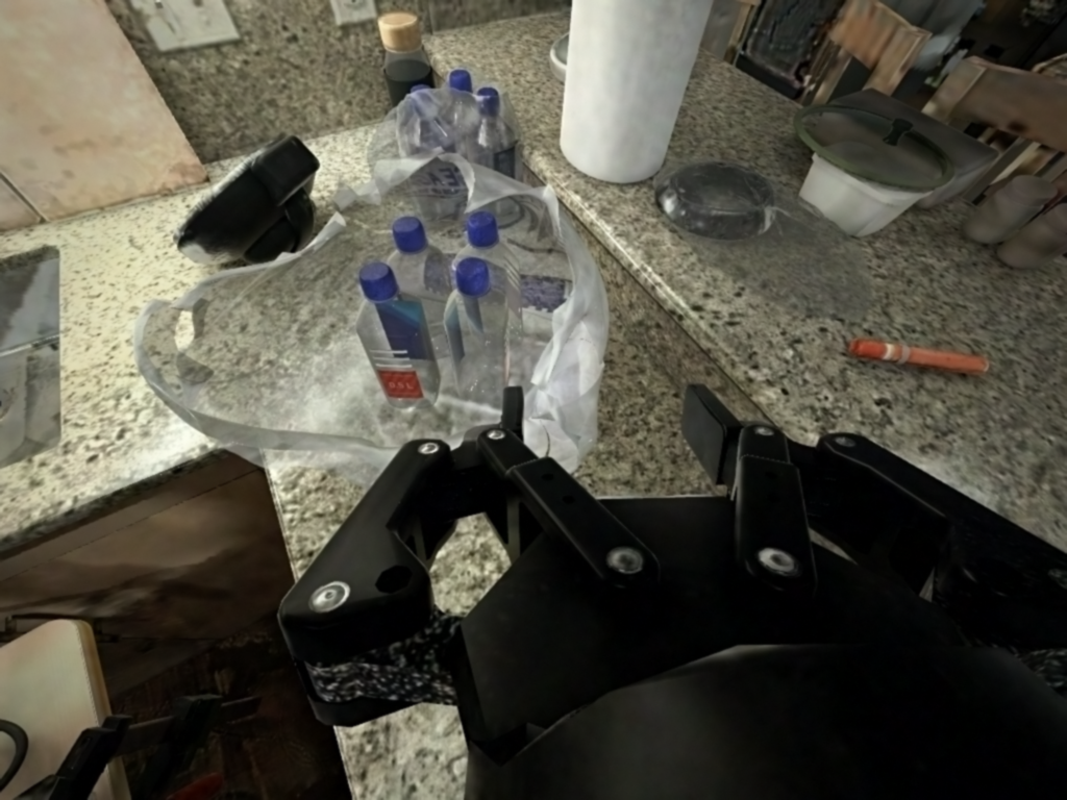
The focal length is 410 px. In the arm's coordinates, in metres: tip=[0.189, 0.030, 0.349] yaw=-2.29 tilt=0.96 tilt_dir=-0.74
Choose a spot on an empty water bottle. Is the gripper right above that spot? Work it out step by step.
Empty water bottle: pixel (394, 338)
Going straight down, the gripper lands at: (551, 547)
Offset right in the picture: about -0.149 m
Offset up in the picture: about 0.164 m
Picture right, in the arm's axes = (cos(yaw), sin(yaw)) = (cos(-2.29), sin(-2.29)) = (-0.659, -0.752)
Picture up, in the arm's axes = (-sin(yaw), cos(yaw)) = (0.752, -0.659)
Move = offset right * picture right + offset up * picture up = -0.149 * (-0.659, -0.752) + 0.164 * (0.752, -0.659) = (0.222, 0.004) m
Goal = tip + move = (0.189, 0.030) + (0.222, 0.004) = (0.411, 0.034) m
Length of the move = sqrt(0.222^2 + 0.004^2) = 0.222 m
Lined up (within 0.02 m)? 0.222 >= 0.02, so no
